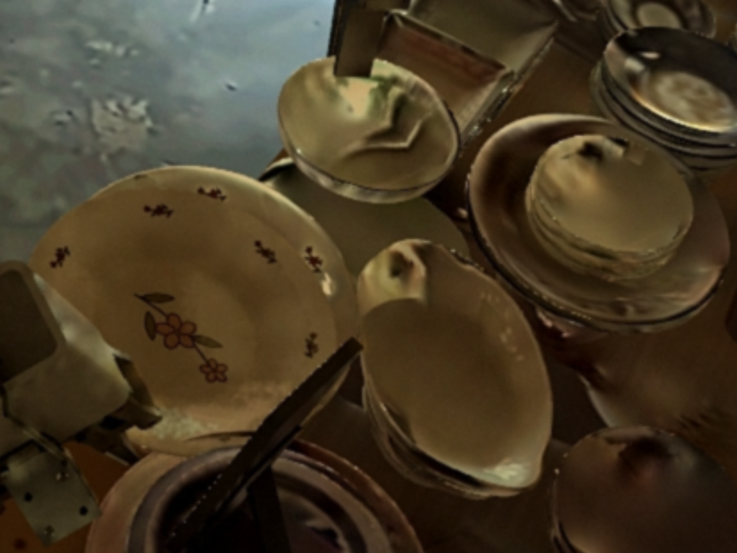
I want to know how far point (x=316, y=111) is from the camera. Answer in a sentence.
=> I'd estimate 1113 millimetres.
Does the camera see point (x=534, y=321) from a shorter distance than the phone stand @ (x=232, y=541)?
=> Nope.
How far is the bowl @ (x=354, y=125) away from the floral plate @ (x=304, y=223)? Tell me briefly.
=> approx 74 millimetres
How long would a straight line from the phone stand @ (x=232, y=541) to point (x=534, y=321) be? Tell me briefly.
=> Roughly 357 millimetres.
